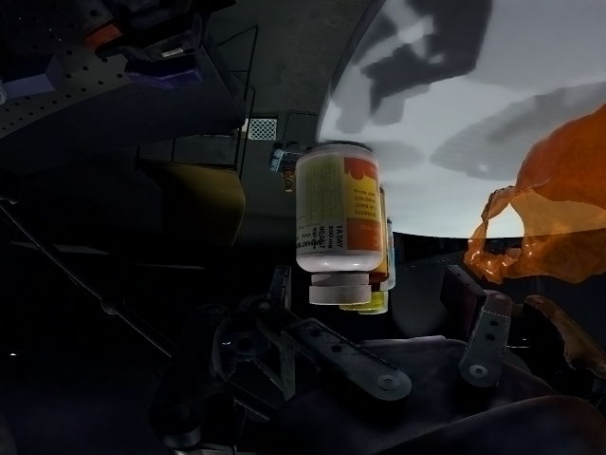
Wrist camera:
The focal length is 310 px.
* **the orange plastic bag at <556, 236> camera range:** 222 millimeters
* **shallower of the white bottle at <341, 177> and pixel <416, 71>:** Pixel <416, 71>
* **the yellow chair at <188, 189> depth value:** 1387 millimeters
